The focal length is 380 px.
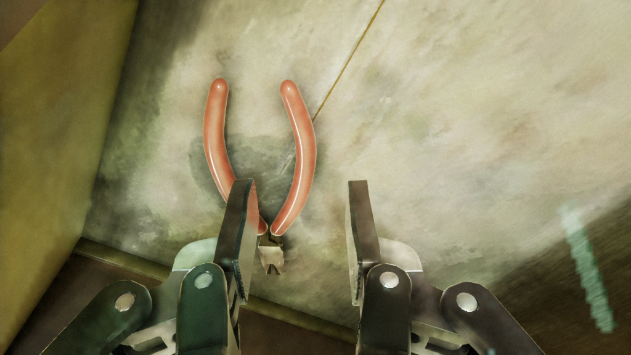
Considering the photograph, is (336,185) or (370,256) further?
(336,185)

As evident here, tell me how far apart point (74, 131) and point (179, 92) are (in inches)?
1.72

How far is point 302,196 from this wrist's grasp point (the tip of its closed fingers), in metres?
0.043

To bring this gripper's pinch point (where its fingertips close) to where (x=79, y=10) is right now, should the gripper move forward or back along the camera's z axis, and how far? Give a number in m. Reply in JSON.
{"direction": "back", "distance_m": 0.044}

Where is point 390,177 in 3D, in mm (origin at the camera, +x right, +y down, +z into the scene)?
(37, 0, 189)

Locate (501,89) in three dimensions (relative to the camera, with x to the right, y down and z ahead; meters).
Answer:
(0.076, -0.036, 0.156)

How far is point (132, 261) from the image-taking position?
23.5cm

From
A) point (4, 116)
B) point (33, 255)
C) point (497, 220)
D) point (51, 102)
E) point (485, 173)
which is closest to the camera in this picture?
point (4, 116)

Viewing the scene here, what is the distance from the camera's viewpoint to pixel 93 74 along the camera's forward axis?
0.420 feet

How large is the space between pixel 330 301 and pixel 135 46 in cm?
19.4

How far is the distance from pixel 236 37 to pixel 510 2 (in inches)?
3.94

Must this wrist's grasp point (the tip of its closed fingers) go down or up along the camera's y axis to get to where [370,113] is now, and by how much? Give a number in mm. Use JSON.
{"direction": "up", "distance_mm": 35}

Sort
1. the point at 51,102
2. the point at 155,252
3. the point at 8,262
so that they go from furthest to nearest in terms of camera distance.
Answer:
the point at 155,252 > the point at 8,262 > the point at 51,102

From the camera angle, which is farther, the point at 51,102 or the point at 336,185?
the point at 336,185

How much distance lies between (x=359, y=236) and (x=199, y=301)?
4.8 cm

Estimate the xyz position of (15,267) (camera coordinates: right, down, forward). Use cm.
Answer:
(-10.9, 3.3, 13.9)

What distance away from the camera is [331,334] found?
275 millimetres

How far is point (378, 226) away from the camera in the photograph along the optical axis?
0.696 feet

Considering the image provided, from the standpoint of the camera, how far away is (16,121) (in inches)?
3.62

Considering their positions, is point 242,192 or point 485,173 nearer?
point 242,192

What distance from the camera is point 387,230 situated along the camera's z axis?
0.702 ft

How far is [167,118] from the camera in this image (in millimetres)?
172

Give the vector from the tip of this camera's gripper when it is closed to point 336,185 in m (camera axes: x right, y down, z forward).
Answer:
(0.015, -0.003, 0.052)

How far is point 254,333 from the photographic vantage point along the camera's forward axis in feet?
0.813

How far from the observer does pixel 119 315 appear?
0.300 ft

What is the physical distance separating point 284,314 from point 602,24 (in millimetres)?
233

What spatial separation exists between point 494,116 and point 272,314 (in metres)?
0.187
